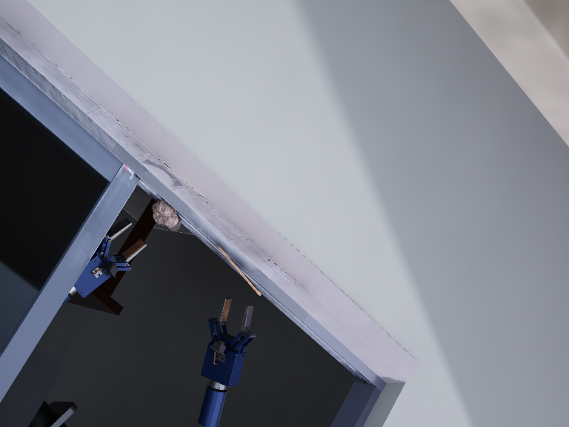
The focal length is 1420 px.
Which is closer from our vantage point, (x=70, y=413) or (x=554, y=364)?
(x=70, y=413)

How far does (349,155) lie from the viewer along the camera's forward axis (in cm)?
328.7

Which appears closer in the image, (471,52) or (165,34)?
(165,34)

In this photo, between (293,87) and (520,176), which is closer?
(293,87)

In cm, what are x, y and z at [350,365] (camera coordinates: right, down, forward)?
(16.2, 37.5, 349.0)

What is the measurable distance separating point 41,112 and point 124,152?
21.1 centimetres

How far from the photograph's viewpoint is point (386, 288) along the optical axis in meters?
3.405

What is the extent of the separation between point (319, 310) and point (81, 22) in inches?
36.40

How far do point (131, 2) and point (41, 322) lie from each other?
672 millimetres

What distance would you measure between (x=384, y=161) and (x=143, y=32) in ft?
2.464

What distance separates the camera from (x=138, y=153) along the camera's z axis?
2.953 meters

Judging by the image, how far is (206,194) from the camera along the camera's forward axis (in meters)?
3.022

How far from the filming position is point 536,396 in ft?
12.499

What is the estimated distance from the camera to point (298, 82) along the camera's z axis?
10.388 feet

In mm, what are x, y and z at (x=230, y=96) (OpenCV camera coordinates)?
(-116, -253, 3047)

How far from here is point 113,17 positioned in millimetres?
2837

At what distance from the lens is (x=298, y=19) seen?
3150 mm
